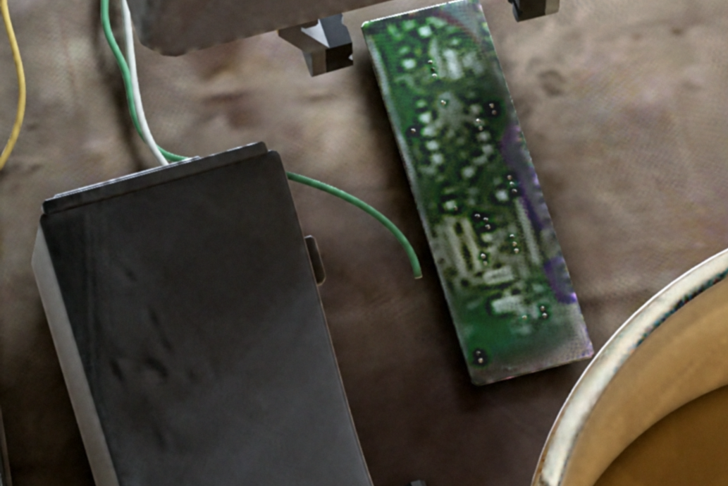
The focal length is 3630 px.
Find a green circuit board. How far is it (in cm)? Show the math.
Pixel: (434, 99)
Edges: (418, 208), (535, 171)
Size in the image = √((535 − 418)² + (208 − 171)²) = 123 px
Physical size ≈ 4.2 cm
Distance from the camera = focal length × physical size ÷ size in the image = 3630 × 4.2 ÷ 123 = 124.0 cm
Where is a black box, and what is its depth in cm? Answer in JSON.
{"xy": [215, 273], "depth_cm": 114.9}
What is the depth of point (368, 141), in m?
1.240
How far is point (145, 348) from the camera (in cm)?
113.8
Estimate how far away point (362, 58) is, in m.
1.252
